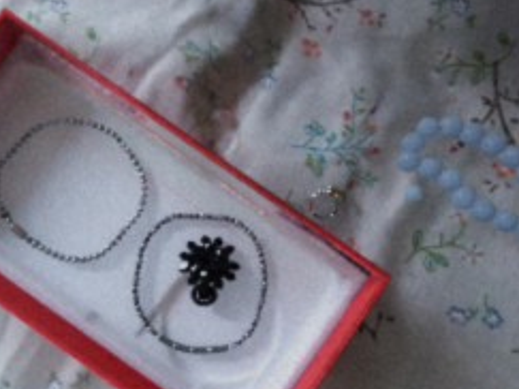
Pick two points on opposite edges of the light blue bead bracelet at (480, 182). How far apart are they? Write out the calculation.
Actual span ~ 3.8 cm
Edges: (463, 209), (506, 141)
Span in pixels = sqrt((506 - 463)**2 + (209 - 141)**2) = 80 px
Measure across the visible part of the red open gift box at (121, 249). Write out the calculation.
Actual span ~ 9.5 cm
Edges: (55, 345), (197, 141)
Span in pixels = sqrt((197 - 55)**2 + (345 - 141)**2) = 249 px
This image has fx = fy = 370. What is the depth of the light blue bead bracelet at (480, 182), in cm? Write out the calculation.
Depth = focal length * actual span / span in pixels = 370 * 3.8 / 80 = 17.6 cm
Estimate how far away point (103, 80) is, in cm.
14.2
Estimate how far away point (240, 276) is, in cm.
16.2
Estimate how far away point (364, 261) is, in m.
0.140
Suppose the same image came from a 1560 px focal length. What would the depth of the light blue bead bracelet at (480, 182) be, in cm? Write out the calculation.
Depth = focal length * actual span / span in pixels = 1560 * 3.8 / 80 = 74.1 cm
